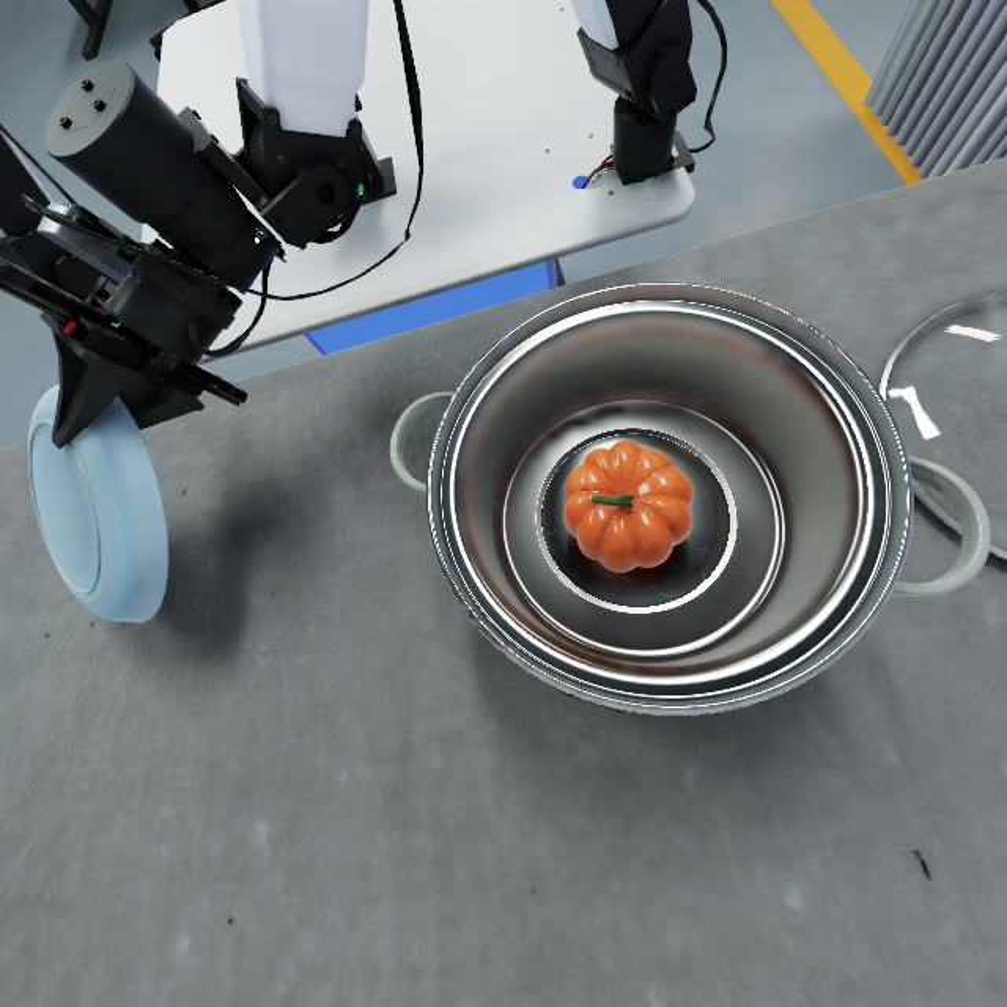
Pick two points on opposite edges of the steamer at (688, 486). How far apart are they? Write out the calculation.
Real size ≈ 23.7 cm
Edges: (471, 619), (868, 377)
Size in pixels = √((868 − 471)² + (619 − 377)²) = 465 px
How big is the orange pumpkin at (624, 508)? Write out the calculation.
Real size ≈ 7.6 cm
Edges: (582, 551), (671, 462)
Size in pixels = √((671 − 582)² + (551 − 462)²) = 126 px
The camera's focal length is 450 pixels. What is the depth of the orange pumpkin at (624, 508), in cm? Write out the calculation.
Depth = focal length × real size ÷ size in pixels = 450 × 7.6 ÷ 126 = 27.1 cm
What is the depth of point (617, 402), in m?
0.34
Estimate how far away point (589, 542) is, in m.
0.27
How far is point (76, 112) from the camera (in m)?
0.23
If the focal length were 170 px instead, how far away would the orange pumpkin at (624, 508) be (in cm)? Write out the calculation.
Depth = focal length × real size ÷ size in pixels = 170 × 7.6 ÷ 126 = 10.3 cm
